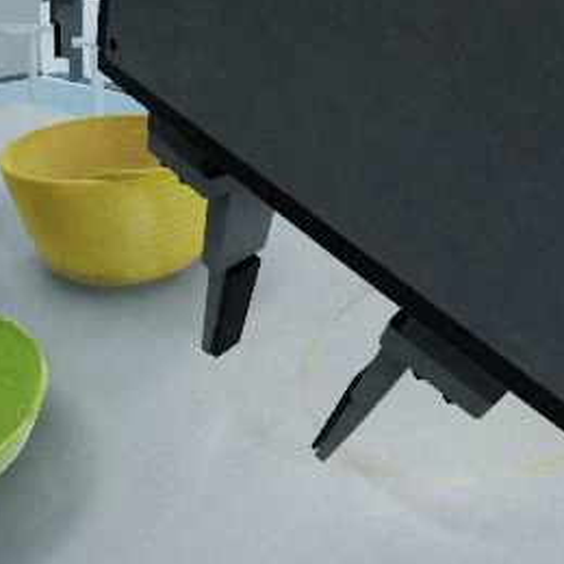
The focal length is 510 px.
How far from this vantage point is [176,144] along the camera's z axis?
119 millimetres

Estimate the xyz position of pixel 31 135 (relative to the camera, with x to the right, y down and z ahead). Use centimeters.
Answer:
(-24.5, -13.4, 43.8)

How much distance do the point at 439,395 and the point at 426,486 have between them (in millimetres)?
79

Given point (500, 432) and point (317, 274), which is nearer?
point (500, 432)

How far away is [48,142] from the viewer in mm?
461

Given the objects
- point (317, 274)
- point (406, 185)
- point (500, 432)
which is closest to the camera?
point (406, 185)

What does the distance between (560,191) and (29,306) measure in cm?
40.1

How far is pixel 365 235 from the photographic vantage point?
0.286 feet

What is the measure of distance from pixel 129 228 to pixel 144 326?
7.4cm

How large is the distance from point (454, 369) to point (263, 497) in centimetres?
19.5

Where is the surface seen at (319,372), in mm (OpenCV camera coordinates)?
(26, 62, 346)

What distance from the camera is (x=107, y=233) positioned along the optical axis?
0.366 meters

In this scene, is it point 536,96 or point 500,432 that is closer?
point 536,96

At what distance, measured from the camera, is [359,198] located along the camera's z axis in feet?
0.277

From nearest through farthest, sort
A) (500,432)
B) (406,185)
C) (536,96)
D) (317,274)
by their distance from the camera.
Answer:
(536,96) < (406,185) < (500,432) < (317,274)

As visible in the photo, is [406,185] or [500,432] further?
[500,432]

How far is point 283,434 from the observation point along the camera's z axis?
295 millimetres

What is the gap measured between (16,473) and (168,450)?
8.8 cm

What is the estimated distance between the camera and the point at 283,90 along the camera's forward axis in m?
0.085

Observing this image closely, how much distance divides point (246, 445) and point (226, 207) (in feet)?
0.636

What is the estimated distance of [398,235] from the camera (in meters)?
0.082

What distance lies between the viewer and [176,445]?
11.06 inches

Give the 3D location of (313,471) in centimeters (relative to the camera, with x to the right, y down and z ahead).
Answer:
(1.7, 10.6, 27.2)
